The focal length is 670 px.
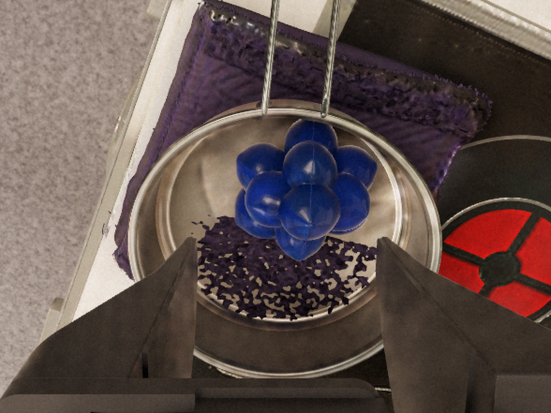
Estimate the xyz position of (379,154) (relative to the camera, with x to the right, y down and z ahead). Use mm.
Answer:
(35, -18, 229)

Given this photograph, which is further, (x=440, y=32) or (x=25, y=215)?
(x=25, y=215)

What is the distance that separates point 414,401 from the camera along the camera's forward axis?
150 mm

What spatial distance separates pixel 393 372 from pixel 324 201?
2.18 inches

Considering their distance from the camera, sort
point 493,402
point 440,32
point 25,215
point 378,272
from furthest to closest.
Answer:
point 25,215, point 440,32, point 378,272, point 493,402

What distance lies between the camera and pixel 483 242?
10.20 inches

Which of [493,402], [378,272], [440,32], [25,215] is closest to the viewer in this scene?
[493,402]

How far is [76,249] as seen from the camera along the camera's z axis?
99.1cm

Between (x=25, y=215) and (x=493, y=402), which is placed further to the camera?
(x=25, y=215)

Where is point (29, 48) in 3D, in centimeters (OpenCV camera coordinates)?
(-32.2, -20.7, 86.8)

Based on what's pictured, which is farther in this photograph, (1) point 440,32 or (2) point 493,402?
(1) point 440,32

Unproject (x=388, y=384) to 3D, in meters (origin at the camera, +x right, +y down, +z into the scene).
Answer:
(0.048, 0.076, 0.288)

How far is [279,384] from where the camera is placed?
104mm

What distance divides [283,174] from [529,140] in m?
0.095

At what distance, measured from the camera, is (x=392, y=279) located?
0.547 feet

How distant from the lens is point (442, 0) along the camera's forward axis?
223 mm

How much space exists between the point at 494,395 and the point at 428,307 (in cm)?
3.1

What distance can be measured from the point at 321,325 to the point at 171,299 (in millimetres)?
122

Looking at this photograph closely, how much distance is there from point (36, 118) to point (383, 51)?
30.42 inches

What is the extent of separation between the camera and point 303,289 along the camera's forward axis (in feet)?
0.821

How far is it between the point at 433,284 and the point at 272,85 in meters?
0.099

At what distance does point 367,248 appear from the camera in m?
0.243

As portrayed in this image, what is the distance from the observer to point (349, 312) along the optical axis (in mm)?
251
